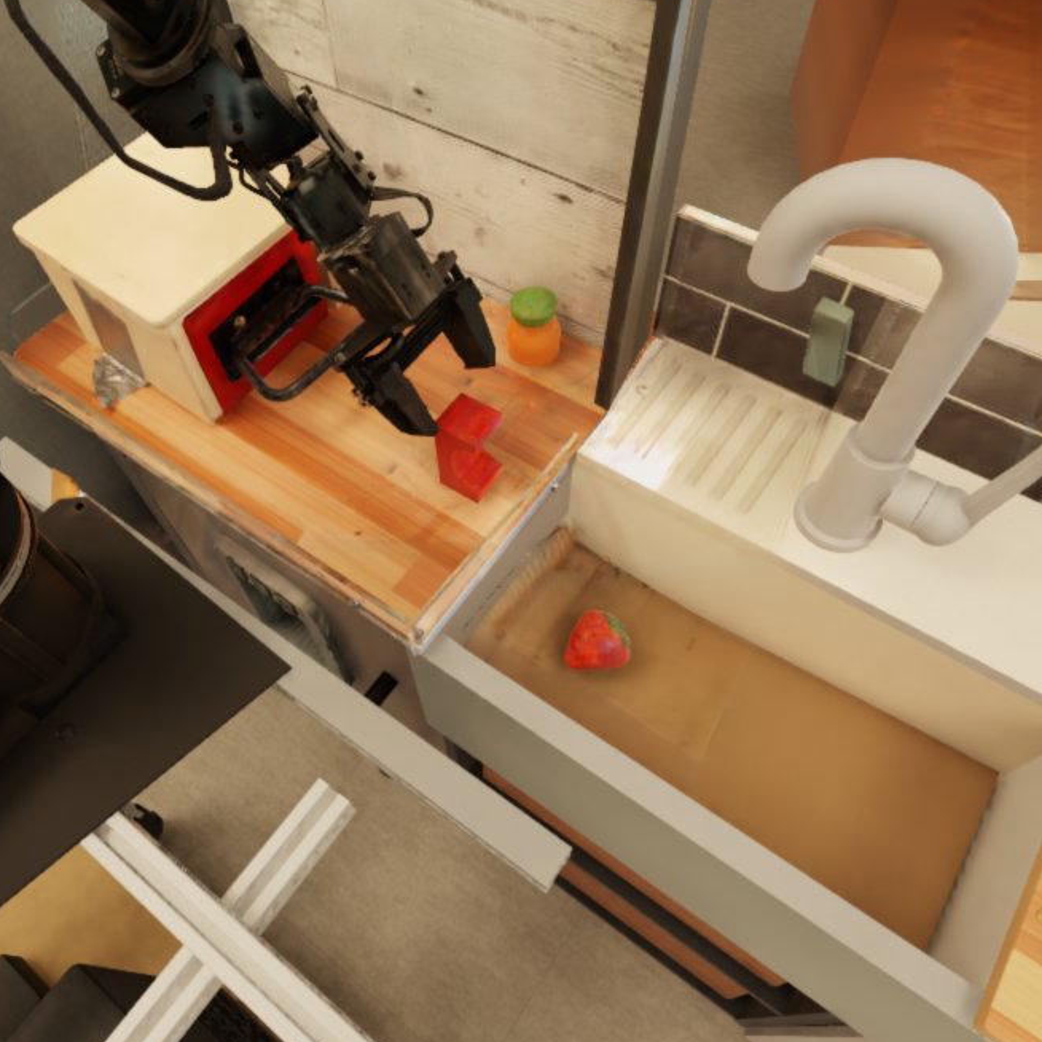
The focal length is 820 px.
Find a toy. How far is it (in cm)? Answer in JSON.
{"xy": [526, 348], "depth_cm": 55.6}
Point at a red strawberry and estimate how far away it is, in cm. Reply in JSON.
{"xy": [598, 652], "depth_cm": 53.6}
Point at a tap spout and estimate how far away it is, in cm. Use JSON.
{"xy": [953, 219], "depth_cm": 31.2}
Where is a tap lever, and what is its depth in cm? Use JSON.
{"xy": [956, 515], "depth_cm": 42.5}
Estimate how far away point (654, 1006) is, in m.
0.82
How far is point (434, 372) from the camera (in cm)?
57.5
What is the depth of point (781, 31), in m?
1.72
